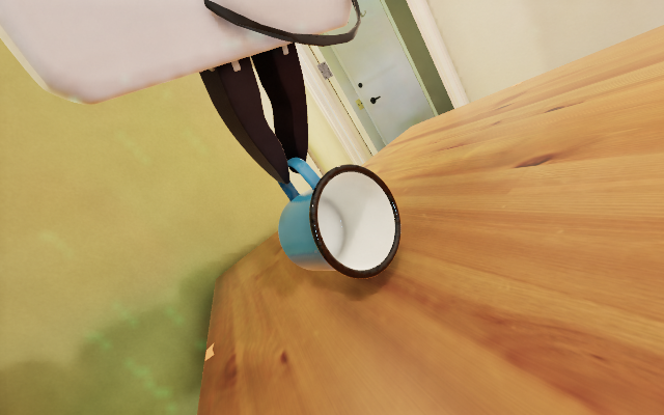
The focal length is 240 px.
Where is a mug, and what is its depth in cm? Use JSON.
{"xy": [364, 245], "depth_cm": 23.4}
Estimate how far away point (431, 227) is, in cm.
24.3
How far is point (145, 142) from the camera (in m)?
0.527
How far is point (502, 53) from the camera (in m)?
0.728
